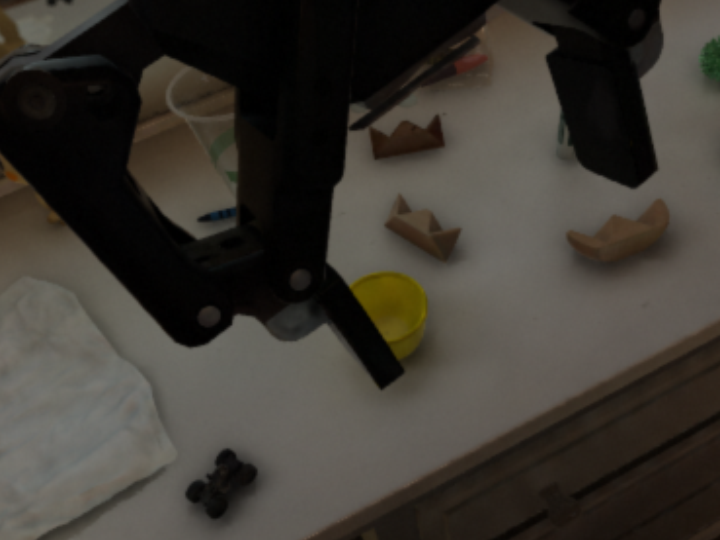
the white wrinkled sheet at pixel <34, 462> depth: 415 mm
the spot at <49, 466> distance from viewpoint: 413 mm
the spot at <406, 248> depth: 498 mm
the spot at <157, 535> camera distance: 380 mm
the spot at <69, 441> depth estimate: 420 mm
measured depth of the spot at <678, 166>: 515 mm
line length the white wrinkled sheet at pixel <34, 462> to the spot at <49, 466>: 12 mm
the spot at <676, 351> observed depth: 424 mm
